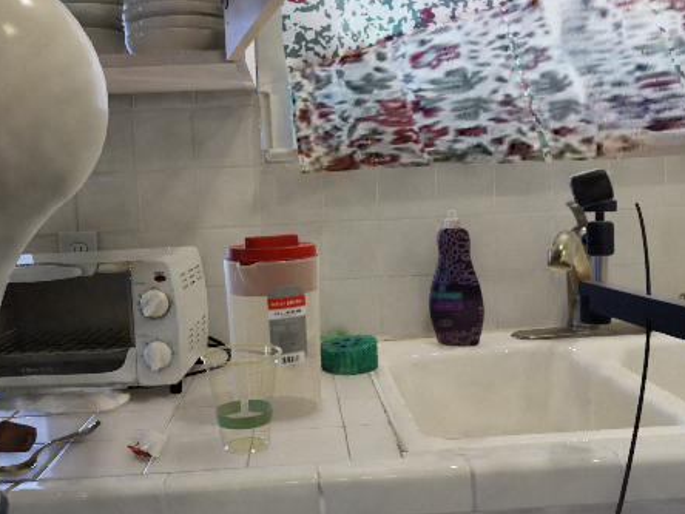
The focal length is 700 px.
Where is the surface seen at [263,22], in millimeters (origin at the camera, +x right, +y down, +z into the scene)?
(-89, -263, 785)

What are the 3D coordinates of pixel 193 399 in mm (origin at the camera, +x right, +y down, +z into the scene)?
(-213, 203, 1008)

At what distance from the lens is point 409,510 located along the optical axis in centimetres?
72.7

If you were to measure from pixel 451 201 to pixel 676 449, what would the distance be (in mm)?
675

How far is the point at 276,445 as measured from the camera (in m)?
0.813

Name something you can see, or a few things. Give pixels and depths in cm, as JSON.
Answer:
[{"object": "red round pitcher lid", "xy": [253, 249], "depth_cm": 87.7}, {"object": "clear plastic cup", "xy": [235, 365], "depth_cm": 75.5}, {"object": "bowl", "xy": [185, 5], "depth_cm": 105.8}, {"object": "purple dish soap bottle", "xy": [462, 287], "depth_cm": 123.3}, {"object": "small crumpled packet", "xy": [153, 446], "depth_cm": 80.0}]

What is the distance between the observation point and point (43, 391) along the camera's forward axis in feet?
3.506

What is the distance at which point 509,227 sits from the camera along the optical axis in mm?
1343

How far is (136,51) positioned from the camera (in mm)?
1096

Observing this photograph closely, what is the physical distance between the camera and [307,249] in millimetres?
900

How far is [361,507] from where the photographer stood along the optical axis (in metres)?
0.723

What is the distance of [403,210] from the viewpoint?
4.349 ft

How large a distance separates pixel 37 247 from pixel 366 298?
0.614 m

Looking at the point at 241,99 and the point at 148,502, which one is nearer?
the point at 148,502

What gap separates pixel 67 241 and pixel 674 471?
1.043m

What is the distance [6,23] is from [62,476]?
0.608 metres

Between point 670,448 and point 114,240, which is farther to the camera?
point 114,240

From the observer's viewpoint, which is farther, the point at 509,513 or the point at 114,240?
the point at 114,240
